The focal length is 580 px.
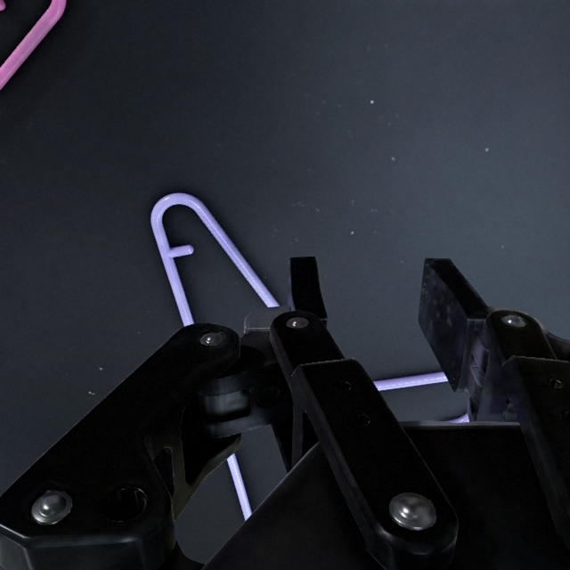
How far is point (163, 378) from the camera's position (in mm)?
105

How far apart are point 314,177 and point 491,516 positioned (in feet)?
0.965

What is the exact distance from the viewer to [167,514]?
0.256 ft

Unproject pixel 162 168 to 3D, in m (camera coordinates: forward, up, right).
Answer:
(0.356, 0.071, -0.075)

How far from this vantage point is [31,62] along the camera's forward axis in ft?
1.079

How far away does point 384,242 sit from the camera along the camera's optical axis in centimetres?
37.7

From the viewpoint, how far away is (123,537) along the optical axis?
74mm

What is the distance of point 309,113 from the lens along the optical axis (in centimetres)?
34.0

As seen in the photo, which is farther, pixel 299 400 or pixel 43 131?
pixel 43 131

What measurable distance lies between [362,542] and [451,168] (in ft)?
1.019

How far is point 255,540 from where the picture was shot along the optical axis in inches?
3.00

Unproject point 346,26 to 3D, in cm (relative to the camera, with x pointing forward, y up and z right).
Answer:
(31.8, 14.2, 3.3)

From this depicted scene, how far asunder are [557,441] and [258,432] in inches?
15.07

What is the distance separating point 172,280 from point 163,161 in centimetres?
7.8

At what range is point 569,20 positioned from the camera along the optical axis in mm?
315

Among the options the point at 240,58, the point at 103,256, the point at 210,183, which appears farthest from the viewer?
the point at 103,256

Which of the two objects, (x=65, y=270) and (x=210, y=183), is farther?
(x=65, y=270)
